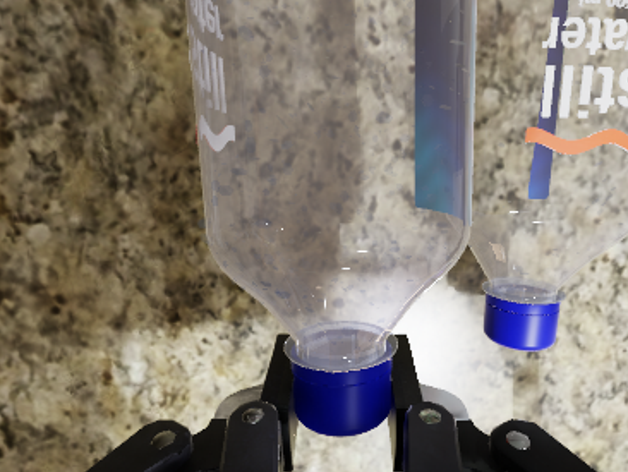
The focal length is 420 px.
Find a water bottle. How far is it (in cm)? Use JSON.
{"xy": [311, 107], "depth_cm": 7.8}
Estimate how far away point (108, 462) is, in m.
0.086
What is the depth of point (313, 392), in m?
0.111
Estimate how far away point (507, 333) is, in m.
0.169
